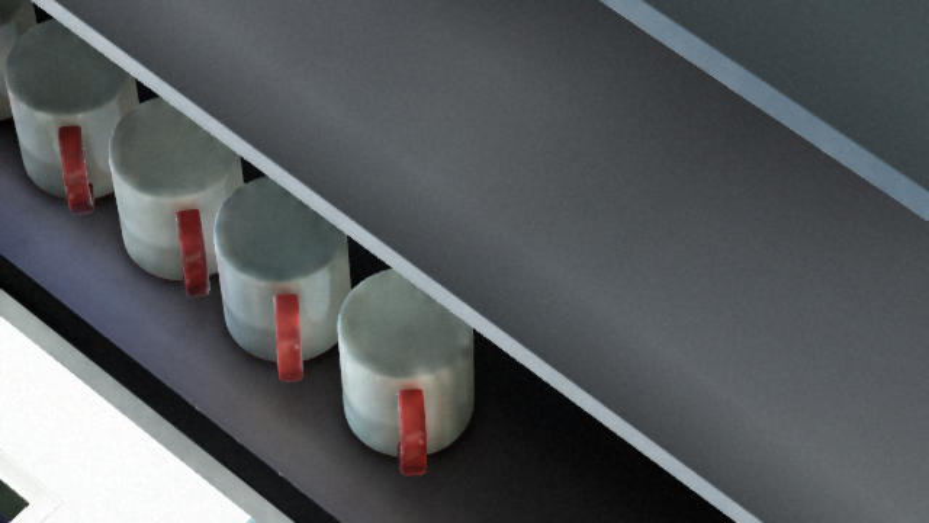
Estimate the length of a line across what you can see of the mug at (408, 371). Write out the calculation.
Real span ~ 8.1 cm
Edge pixels: (341, 374), (473, 370)
Apparent span = sqrt((473 - 341)**2 + (374 - 370)**2) = 132 px
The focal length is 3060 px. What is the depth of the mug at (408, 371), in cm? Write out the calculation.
Distance = focal length * real span / apparent span = 3060 * 8.1 / 132 = 187.8 cm
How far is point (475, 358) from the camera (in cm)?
194.2
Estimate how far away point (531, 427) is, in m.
1.913
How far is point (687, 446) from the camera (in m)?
1.499
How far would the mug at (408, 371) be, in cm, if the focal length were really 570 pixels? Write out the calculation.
Distance = focal length * real span / apparent span = 570 * 8.1 / 132 = 35.0 cm
